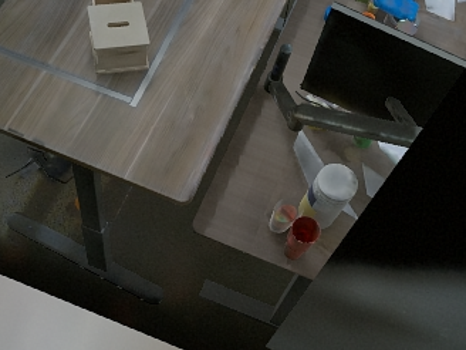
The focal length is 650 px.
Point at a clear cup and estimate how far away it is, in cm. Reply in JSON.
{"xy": [274, 224], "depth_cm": 175.0}
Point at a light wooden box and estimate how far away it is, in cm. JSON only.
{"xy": [125, 23], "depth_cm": 178.1}
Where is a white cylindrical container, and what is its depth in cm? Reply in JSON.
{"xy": [320, 208], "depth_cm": 170.0}
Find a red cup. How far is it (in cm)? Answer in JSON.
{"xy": [299, 232], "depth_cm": 174.5}
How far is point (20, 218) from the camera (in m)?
2.503
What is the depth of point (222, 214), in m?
1.807
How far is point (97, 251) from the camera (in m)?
2.283
